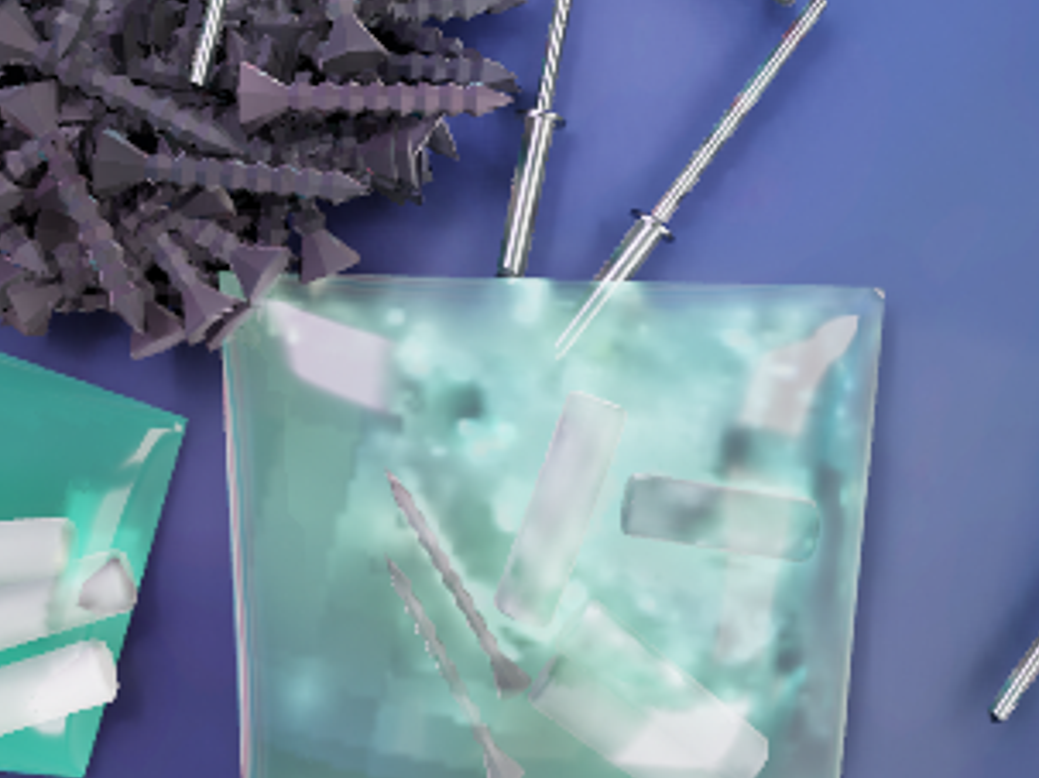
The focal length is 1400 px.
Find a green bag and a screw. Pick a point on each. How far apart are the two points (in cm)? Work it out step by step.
Green bag: at (591, 553), depth ≈ 13.5 cm
Screw: at (36, 107), depth ≈ 13.8 cm
Offset across the image ≈ 7.0 cm
Depth offset = 13.8 - 13.5 = 0.3 cm
Distance = √(offset across the image² + depth offset²) = √(7.0² + 0.3²) = 7.0 cm
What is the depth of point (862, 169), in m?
0.151
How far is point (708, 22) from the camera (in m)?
0.152
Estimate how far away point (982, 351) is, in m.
0.150
